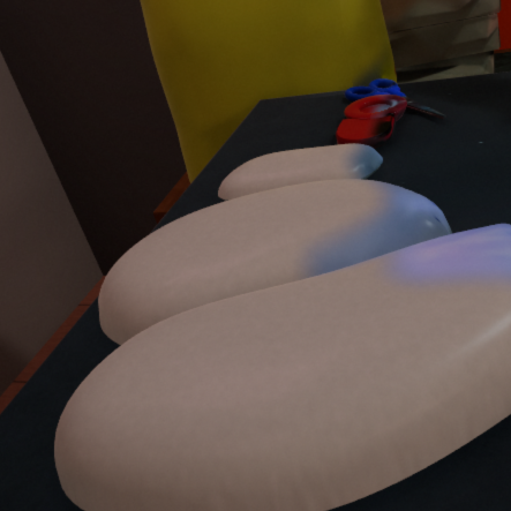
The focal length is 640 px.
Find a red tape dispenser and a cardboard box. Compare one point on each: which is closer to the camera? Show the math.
Red tape dispenser: pixel (377, 125), depth: about 62.5 cm
Cardboard box: pixel (463, 44), depth: about 97.3 cm
Comparison: 62.5 < 97.3
Closer to the camera: red tape dispenser
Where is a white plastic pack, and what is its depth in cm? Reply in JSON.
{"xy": [258, 433], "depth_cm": 27.5}
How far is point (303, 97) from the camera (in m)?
0.77
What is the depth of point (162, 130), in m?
1.82
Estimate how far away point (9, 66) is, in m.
1.81
